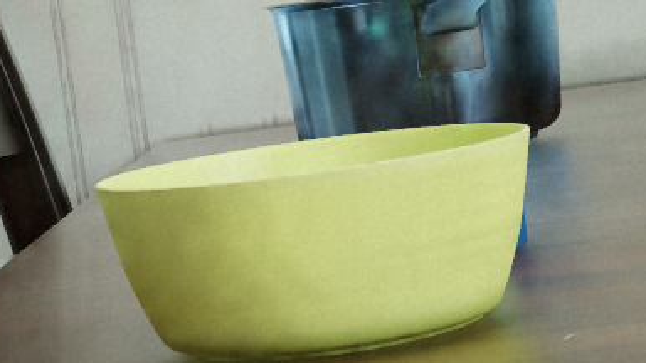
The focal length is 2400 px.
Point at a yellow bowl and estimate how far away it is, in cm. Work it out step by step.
Pixel: (426, 247)
Edge pixels: (124, 273), (521, 220)
Size in pixels = sqrt((521 - 124)^2 + (273 - 220)^2) = 401 px
True size: about 10.6 cm
Distance from the camera = focal length * true size / size in pixels = 2400 * 10.6 / 401 = 63.4 cm
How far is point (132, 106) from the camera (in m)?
1.616
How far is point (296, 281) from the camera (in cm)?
60.4
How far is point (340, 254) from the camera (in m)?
0.601
